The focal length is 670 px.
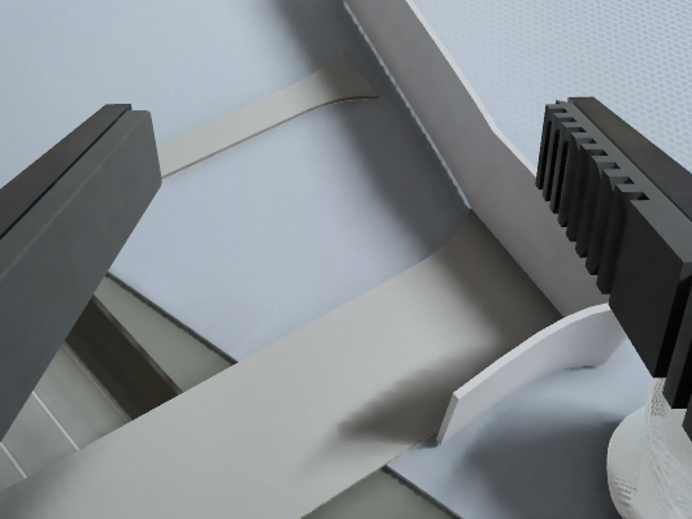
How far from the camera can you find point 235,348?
0.255 metres

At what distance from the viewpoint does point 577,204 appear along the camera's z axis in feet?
0.261

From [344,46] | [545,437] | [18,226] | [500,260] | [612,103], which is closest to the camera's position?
[18,226]

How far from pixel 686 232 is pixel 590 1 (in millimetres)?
335

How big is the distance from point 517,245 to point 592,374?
2.20 inches

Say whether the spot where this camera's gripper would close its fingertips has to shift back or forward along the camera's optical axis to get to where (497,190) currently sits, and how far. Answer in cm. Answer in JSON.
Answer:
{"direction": "forward", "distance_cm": 15.8}

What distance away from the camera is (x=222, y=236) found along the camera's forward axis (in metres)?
0.280

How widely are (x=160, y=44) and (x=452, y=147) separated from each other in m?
0.163

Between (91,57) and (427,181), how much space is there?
181mm

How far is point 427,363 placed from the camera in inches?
9.74

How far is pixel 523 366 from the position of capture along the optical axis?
215 mm

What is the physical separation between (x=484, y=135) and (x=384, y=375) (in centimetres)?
9.6

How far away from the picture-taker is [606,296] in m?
0.223

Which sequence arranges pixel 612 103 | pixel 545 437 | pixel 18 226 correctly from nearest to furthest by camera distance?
pixel 18 226 → pixel 545 437 → pixel 612 103

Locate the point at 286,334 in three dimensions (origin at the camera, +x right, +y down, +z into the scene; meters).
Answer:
(-0.023, 0.029, 0.257)

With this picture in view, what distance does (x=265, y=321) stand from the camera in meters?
0.260

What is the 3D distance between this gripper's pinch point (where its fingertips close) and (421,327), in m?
0.166

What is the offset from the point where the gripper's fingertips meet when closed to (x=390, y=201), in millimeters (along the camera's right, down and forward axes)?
(19, -8, 191)

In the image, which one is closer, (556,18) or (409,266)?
(409,266)

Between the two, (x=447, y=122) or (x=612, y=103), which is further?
(x=612, y=103)

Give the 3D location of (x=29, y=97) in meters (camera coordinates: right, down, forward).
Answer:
(-0.152, -0.078, 0.322)

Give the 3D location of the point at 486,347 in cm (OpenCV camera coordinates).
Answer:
(5.3, 3.3, 25.0)

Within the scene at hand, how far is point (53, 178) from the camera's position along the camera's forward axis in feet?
0.233

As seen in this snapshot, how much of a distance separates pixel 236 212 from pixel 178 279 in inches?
1.53

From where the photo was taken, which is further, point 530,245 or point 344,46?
point 344,46

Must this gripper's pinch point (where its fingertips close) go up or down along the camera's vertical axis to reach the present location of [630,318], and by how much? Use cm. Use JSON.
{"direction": "down", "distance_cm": 2.2}

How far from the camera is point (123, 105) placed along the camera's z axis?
3.71 inches
